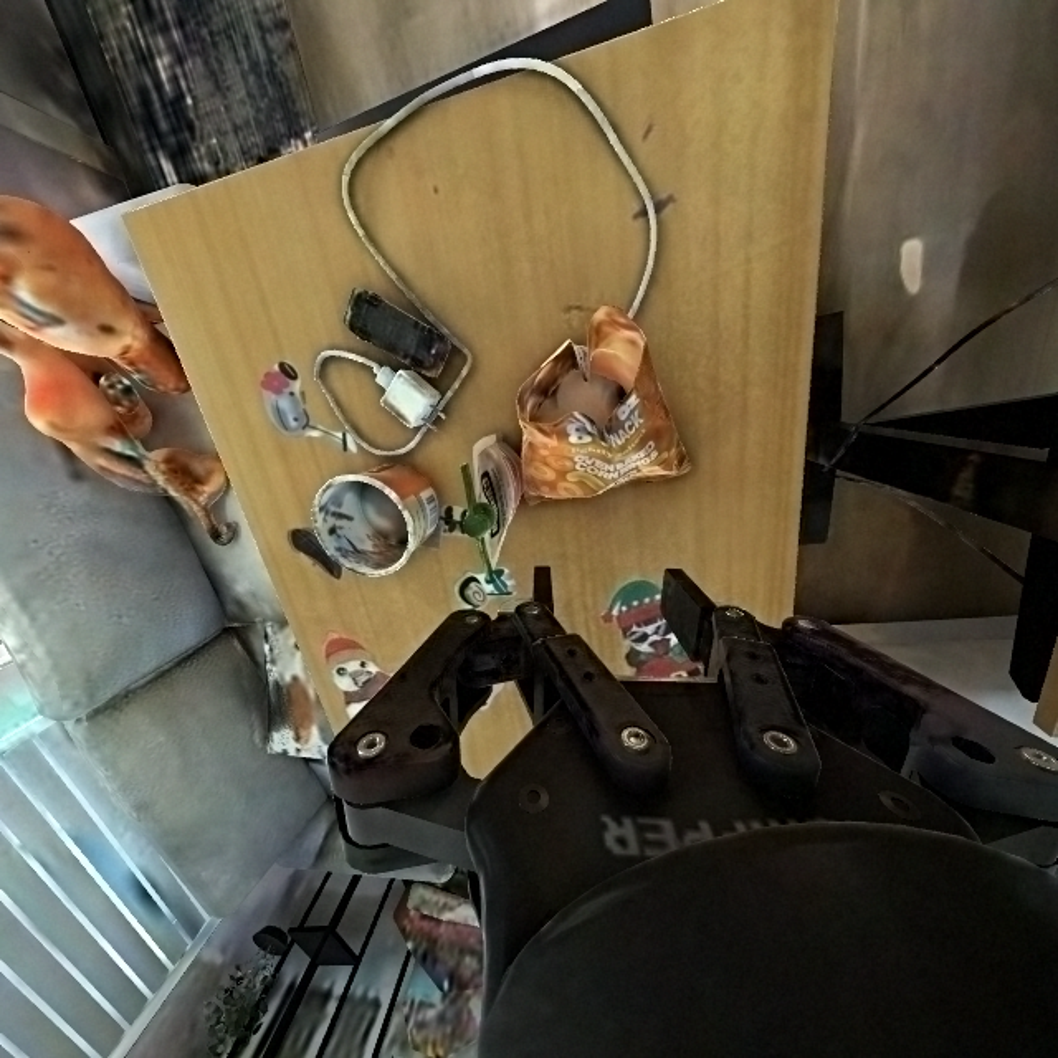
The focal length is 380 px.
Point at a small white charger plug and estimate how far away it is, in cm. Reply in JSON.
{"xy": [409, 390], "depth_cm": 28.6}
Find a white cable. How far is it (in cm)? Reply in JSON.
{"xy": [544, 66], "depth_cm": 22.2}
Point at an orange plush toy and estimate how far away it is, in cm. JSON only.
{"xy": [90, 300], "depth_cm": 63.6}
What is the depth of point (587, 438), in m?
0.229
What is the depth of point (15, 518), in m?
0.819
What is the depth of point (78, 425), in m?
0.769
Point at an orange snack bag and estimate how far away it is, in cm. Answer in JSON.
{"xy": [622, 409], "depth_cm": 21.1}
